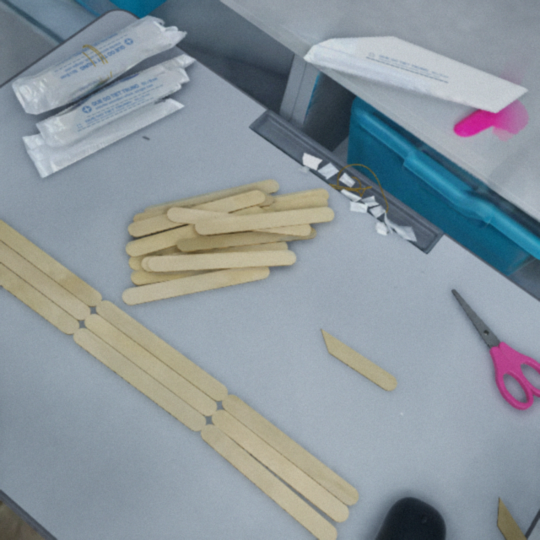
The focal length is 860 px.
**Question:** So how far away from us is the white wrapped stick packet seen at (119, 59) in this picture, in inches? Answer in JSON.
**Answer:** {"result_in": 37.0}

**Question:** Quick check: how far is the white wrapped stick packet seen at (119, 59) from the spot at pixel (166, 227), in inches? Answer in JSON.
**Answer:** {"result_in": 8.1}

**Question:** Could you work out the distance between the spot at pixel (279, 241) and the cut wooden popsicle stick seen at (507, 531), in inches? Answer in JSON.
**Answer:** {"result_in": 13.9}

**Question:** Quick one: the cut wooden popsicle stick seen at (507, 531) or the spot at pixel (427, 159), which is farther out from the camera? Answer in JSON.
**Answer:** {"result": "spot at pixel (427, 159)"}

**Question:** need distance the spot at pixel (180, 221) to the spot at pixel (427, 159)
Measure in inches. Answer in JSON.
**Answer:** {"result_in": 12.2}

